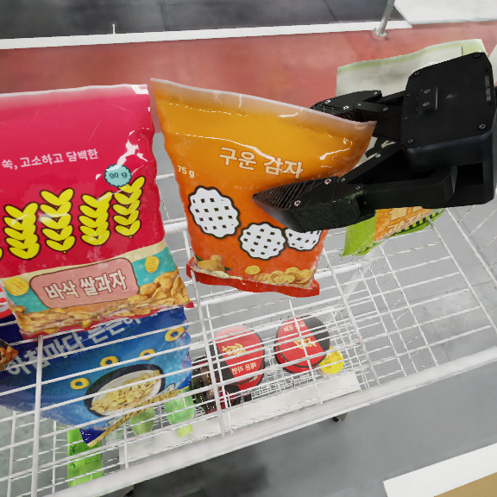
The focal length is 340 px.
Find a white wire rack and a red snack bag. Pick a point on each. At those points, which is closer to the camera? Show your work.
White wire rack: pixel (262, 433), depth ≈ 31.8 cm
Red snack bag: pixel (68, 173), depth ≈ 25.4 cm
Compare the depths: 25.4 < 31.8
Closer to the camera: red snack bag
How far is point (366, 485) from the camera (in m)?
1.073
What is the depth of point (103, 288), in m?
0.299
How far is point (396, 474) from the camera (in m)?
1.095
